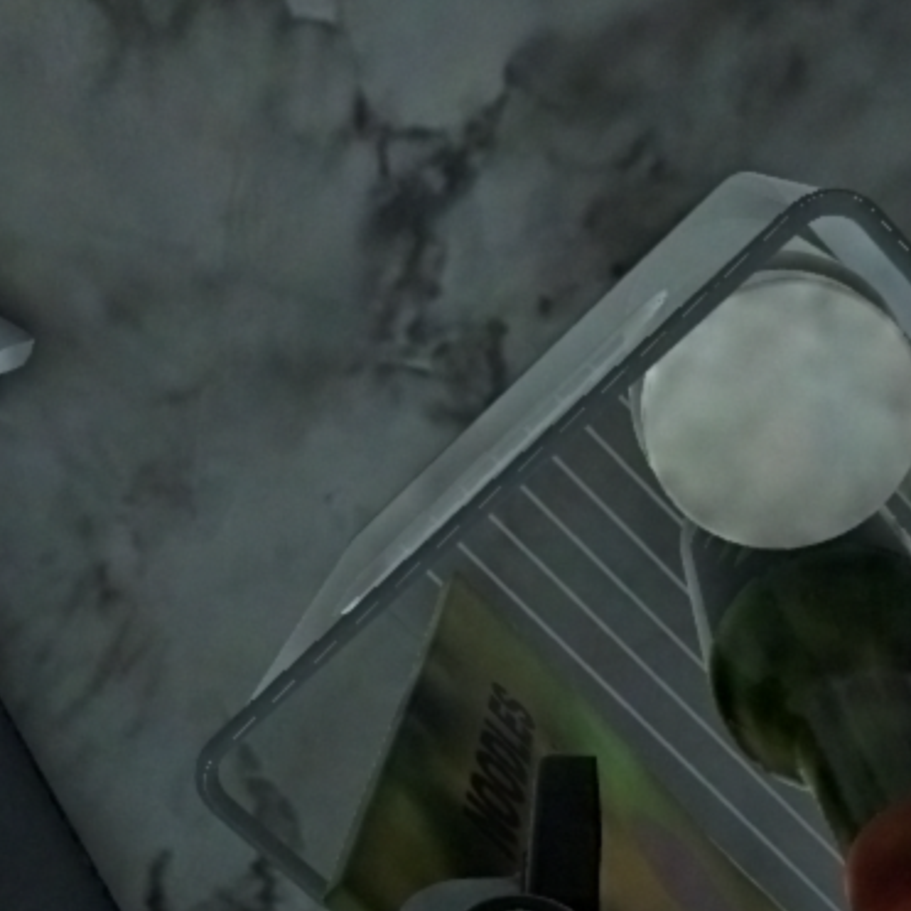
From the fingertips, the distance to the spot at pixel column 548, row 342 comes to nineteen centimetres.
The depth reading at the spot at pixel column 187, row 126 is thirty-two centimetres.
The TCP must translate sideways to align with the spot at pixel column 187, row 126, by twelve centimetres to the left.
